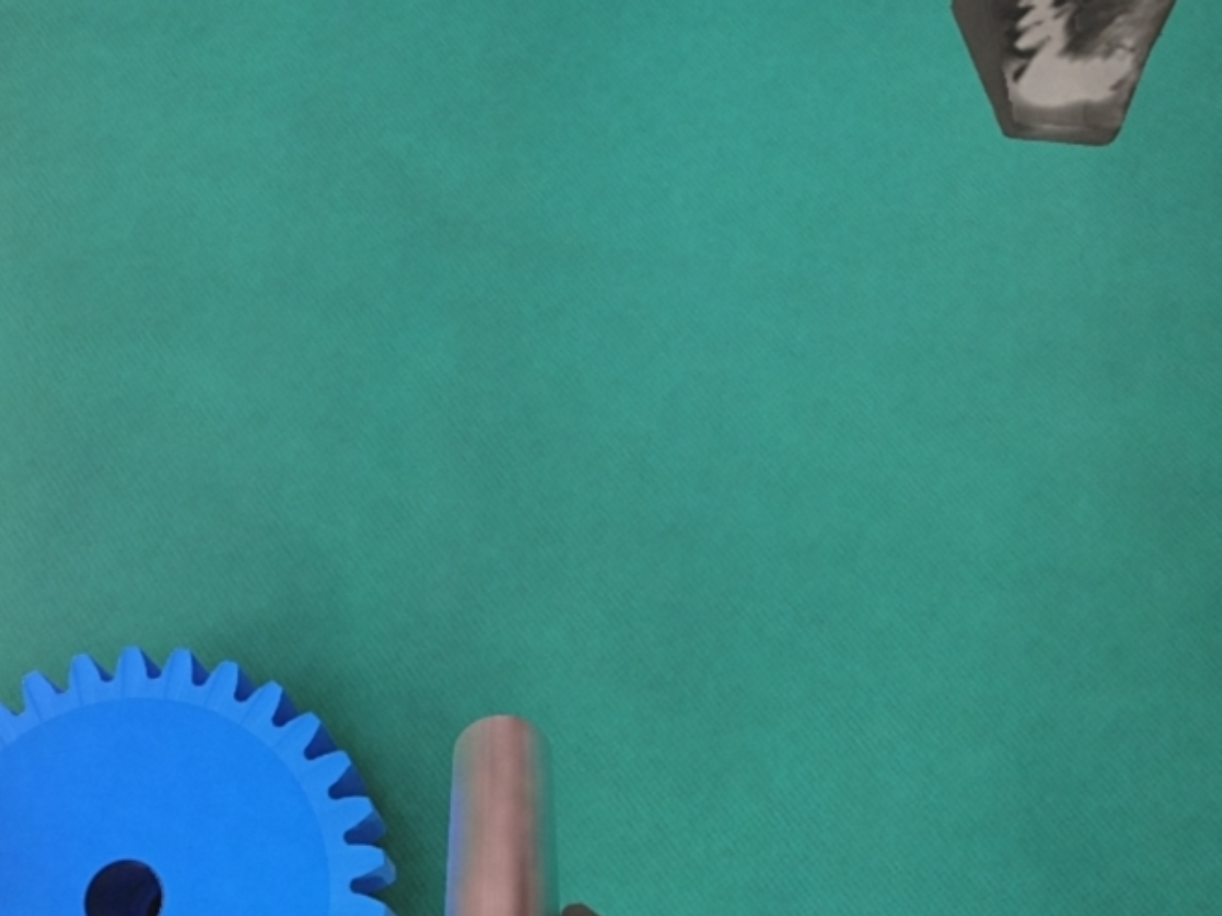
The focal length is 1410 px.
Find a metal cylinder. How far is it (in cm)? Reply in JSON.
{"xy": [505, 889], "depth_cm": 14.2}
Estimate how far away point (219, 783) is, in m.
0.269
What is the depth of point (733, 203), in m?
0.366
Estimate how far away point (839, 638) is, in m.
0.327
